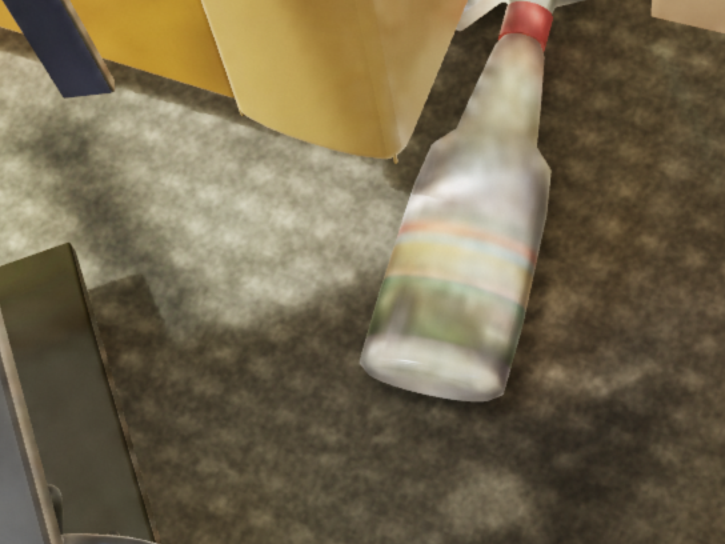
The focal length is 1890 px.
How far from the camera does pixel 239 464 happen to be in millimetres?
1189

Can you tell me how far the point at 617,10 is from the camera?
127.8cm

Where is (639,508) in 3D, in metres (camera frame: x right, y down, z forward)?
(0.167, 0.143, 1.150)

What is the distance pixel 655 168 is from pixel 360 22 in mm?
340

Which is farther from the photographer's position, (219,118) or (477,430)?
(219,118)

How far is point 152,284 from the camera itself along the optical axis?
124.1 centimetres

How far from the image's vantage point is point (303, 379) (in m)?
1.205

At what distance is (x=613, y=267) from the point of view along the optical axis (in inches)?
47.63

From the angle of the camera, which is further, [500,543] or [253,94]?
[500,543]

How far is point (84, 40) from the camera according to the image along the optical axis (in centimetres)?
64.4

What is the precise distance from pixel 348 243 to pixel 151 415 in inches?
6.68

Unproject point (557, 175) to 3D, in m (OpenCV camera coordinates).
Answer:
(0.127, -0.063, 1.238)

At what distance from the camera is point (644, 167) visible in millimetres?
1233

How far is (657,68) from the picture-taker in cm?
125.9

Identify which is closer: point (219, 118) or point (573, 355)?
point (573, 355)

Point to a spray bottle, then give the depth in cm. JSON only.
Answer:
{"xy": [475, 238], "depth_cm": 116.7}

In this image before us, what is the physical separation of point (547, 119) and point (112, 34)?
0.305m

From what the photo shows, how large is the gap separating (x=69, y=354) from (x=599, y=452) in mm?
329
